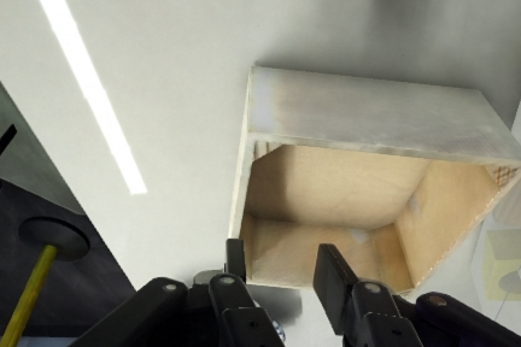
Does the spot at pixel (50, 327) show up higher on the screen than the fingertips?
No.
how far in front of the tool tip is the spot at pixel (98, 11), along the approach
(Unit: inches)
2.5 inches more.
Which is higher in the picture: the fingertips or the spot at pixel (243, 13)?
In the picture, the spot at pixel (243, 13) appears higher than the fingertips.
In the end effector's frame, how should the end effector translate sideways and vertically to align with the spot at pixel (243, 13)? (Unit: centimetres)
Aligning the claw with the spot at pixel (243, 13) in the gripper's frame takes 1.3 centimetres left and 11.1 centimetres up.
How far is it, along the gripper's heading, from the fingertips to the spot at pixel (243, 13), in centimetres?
Roughly 5.7 centimetres.
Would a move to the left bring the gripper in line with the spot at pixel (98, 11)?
Yes
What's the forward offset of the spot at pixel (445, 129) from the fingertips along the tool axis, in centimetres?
About 3.0 centimetres, forward only.
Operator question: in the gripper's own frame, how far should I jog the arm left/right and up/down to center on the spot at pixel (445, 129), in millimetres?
The alignment correction needed for the spot at pixel (445, 129) in the gripper's own frame is 85 millimetres right and 55 millimetres up.
